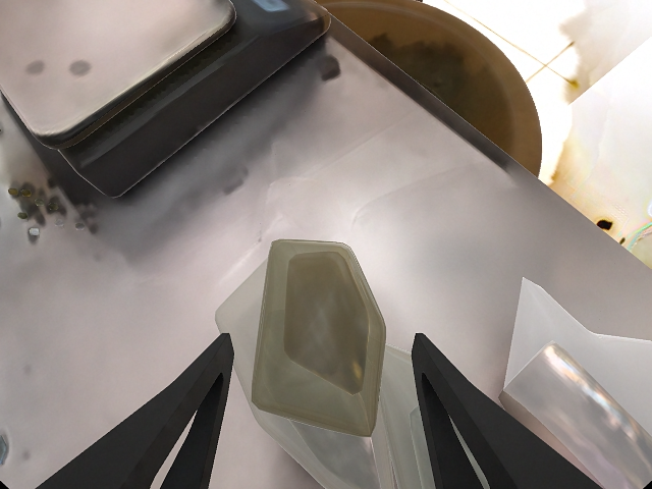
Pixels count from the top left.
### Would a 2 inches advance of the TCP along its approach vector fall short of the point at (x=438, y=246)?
yes

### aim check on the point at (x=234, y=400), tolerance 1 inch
no

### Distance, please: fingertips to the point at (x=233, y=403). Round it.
~3 inches

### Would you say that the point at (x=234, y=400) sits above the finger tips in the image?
no

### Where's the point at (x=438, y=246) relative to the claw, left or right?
right

